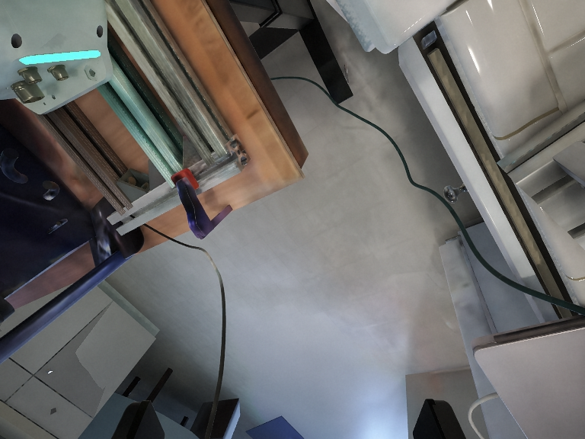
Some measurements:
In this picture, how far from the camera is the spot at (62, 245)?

47.6cm.

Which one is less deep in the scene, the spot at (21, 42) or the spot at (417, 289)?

The spot at (21, 42).

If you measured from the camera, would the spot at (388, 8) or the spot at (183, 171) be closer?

The spot at (388, 8).

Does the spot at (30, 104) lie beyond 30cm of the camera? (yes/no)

Yes.

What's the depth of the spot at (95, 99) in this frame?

40.0cm.

